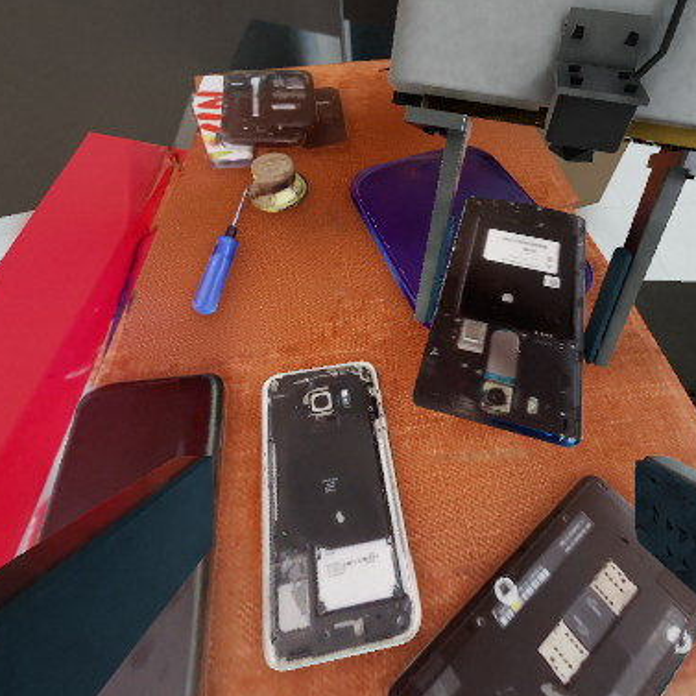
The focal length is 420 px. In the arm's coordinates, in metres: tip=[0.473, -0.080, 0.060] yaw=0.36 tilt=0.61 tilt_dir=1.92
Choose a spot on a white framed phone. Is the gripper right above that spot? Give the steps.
White framed phone: pixel (307, 610)
Spot straight below the gripper: (403, 561)
Error right in the image ≈ -0.044 m
Error up in the image ≈ -0.019 m
Image right, in the arm's axes = (cos(yaw), sin(yaw)) = (cos(0.36), sin(0.36)) = (0.936, 0.352)
Image up, in the arm's axes = (-sin(yaw), cos(yaw)) = (-0.352, 0.936)
Move = error right × image right + error up × image up = -0.044 × (0.936, 0.352) + (-0.019) × (-0.352, 0.936) = (-0.034, -0.033) m
Target = tip + move = (0.473, -0.080) + (-0.034, -0.033) = (0.439, -0.113) m
Distance to move = √((-0.034)² + (-0.033)²) = 0.047 m
Lined up (within 0.02 m)? 0.047 ≥ 0.02, so no
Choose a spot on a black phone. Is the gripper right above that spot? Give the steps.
Black phone: pixel (519, 327)
Spot straight below the gripper: (403, 561)
Error right in the image ≈ 0.060 m
Error up in the image ≈ 0.098 m
Image right, in the arm's axes = (cos(yaw), sin(yaw)) = (cos(0.36), sin(0.36)) = (0.936, 0.352)
Image up, in the arm's axes = (-sin(yaw), cos(yaw)) = (-0.352, 0.936)
Move = error right × image right + error up × image up = 0.060 × (0.936, 0.352) + 0.098 × (-0.352, 0.936) = (0.022, 0.113) m
Target = tip + move = (0.473, -0.080) + (0.022, 0.113) = (0.495, 0.033) m
Distance to move = √(0.022² + 0.113²) = 0.115 m
Lined up (within 0.02 m)? 0.115 ≥ 0.02, so no
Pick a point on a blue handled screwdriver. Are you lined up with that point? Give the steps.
Blue handled screwdriver: pixel (215, 264)
Spot straight below the gripper: (403, 561)
Error right in the image ≈ -0.132 m
Error up in the image ≈ 0.185 m
Image right, in the arm's axes = (cos(yaw), sin(yaw)) = (cos(0.36), sin(0.36)) = (0.936, 0.352)
Image up, in the arm's axes = (-sin(yaw), cos(yaw)) = (-0.352, 0.936)
Move = error right × image right + error up × image up = -0.132 × (0.936, 0.352) + 0.185 × (-0.352, 0.936) = (-0.189, 0.127) m
Target = tip + move = (0.473, -0.080) + (-0.189, 0.127) = (0.284, 0.047) m
Distance to move = √((-0.189)² + 0.127²) = 0.228 m
Lined up (within 0.02 m)? 0.228 ≥ 0.02, so no
